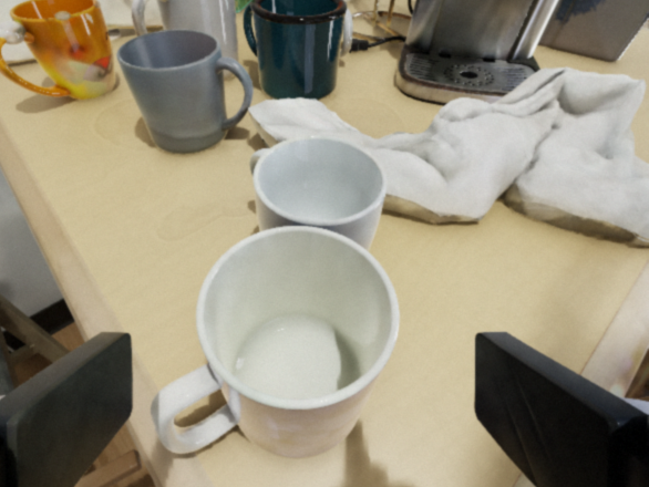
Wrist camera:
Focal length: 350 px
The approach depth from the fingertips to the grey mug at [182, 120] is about 0.22 metres.
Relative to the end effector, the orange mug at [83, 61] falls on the left.
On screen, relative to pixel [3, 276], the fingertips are lower.
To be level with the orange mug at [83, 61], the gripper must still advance 0.29 metres.
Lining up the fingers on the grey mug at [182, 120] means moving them 0.10 metres to the left and 0.12 metres up.
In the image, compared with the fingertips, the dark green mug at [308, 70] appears higher.
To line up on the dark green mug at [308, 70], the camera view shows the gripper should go up.
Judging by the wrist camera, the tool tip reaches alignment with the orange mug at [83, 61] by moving up.
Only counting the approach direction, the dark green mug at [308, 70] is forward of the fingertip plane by 0.29 metres.
